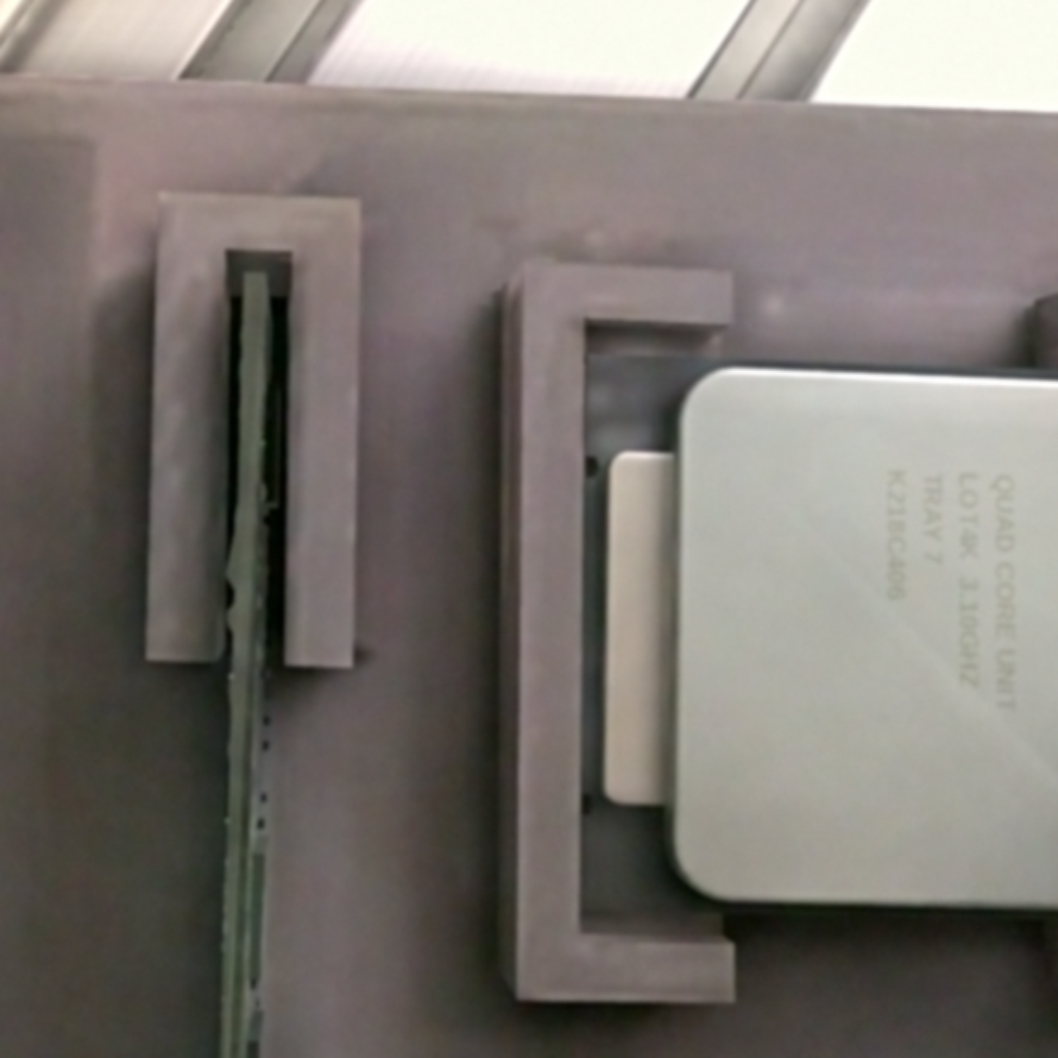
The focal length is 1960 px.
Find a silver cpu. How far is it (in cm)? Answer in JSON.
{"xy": [873, 566], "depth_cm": 15.7}
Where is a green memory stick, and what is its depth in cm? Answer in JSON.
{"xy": [236, 1044], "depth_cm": 13.6}
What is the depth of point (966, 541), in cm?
15.7
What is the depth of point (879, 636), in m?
0.156
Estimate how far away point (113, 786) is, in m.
0.166
